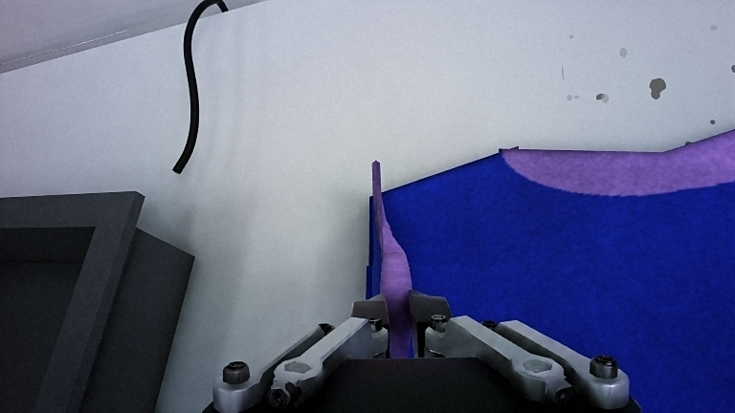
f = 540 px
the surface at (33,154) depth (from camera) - 49.9 centimeters
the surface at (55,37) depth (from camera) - 54.8 centimeters
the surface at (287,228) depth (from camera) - 36.0 centimeters
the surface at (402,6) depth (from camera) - 40.4 centimeters
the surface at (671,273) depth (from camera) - 26.0 centimeters
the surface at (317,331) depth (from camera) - 14.5 centimeters
